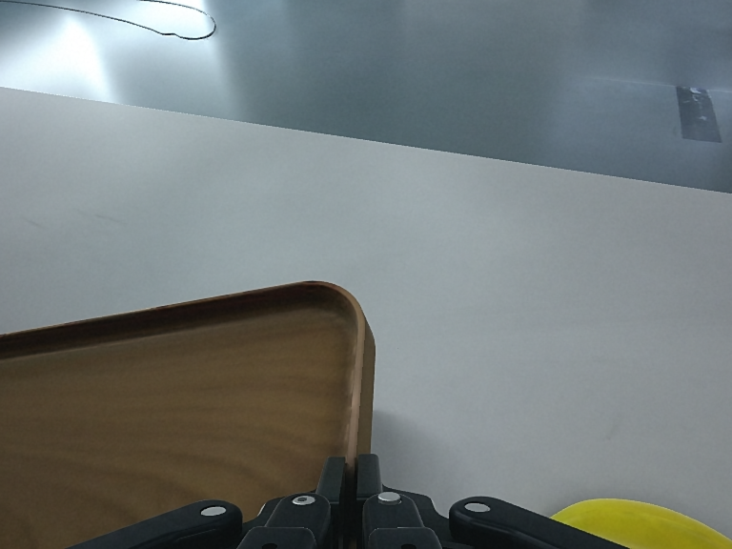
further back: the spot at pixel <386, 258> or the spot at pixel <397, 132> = spot at pixel <397, 132>
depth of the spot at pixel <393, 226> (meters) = 0.370
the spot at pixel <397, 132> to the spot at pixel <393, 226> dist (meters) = 1.725
